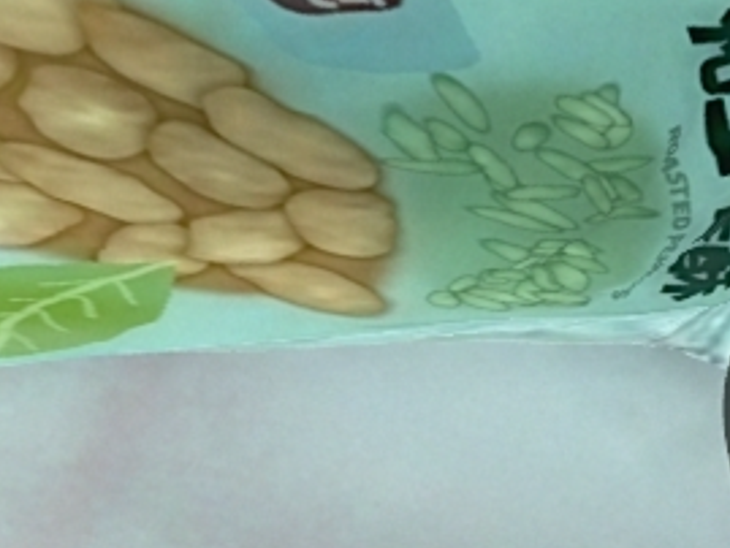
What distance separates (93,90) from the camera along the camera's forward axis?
18.1 cm

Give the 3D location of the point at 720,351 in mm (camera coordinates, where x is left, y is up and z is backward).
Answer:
(-62, -14, -251)

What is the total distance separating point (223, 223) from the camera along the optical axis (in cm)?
19.6

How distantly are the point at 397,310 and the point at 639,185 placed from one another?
41 millimetres

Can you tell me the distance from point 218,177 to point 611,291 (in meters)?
0.062

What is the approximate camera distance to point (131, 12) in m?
0.174

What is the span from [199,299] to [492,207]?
0.047 m

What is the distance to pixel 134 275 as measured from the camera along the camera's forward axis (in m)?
0.206

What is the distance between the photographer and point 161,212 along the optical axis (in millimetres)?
195

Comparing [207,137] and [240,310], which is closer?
[207,137]

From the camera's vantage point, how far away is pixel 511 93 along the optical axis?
181 millimetres

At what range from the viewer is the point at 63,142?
0.187m

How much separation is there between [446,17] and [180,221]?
0.048 metres

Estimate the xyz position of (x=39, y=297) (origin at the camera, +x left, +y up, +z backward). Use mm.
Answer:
(48, -3, -212)

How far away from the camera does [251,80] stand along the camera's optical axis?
0.179 meters

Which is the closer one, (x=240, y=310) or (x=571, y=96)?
(x=571, y=96)

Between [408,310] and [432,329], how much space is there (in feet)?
0.035

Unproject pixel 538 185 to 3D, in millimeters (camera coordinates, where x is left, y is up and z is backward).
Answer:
(-23, 12, -189)

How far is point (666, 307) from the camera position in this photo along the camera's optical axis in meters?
0.214
